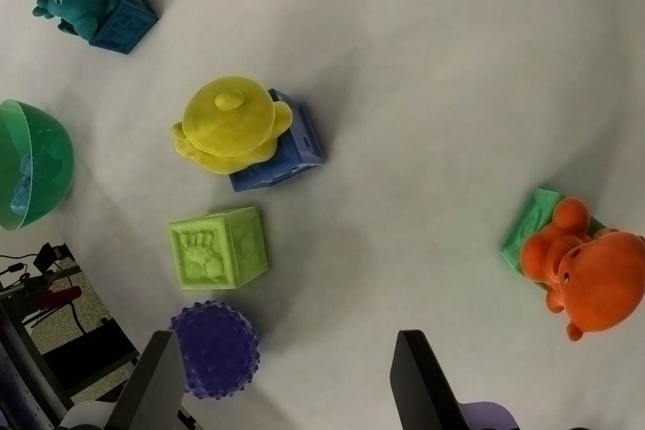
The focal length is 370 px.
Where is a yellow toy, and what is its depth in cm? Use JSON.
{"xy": [232, 124], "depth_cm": 15.8}
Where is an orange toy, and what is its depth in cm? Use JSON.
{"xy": [622, 265], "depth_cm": 10.6}
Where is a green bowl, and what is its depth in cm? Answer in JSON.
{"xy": [21, 134], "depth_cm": 37.1}
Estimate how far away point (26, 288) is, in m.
0.36
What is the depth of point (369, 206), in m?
0.27
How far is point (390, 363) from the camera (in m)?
0.28
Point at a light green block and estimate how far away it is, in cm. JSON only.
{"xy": [228, 251], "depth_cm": 25.5}
